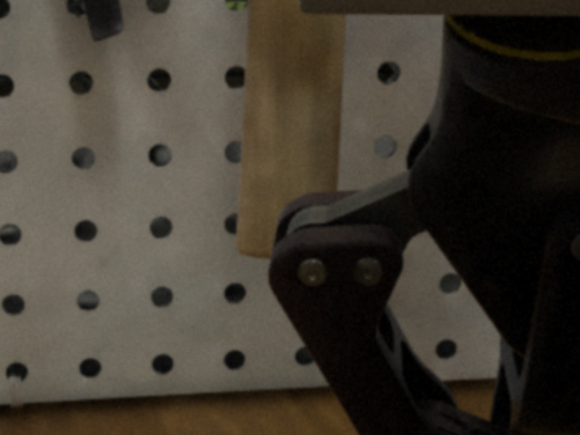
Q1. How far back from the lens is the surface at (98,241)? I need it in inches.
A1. Roughly 14.9in

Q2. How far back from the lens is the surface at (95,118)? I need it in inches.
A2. Roughly 14.3in

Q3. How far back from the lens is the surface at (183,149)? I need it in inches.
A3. Roughly 14.7in

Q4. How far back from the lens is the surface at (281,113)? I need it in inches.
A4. Roughly 11.9in

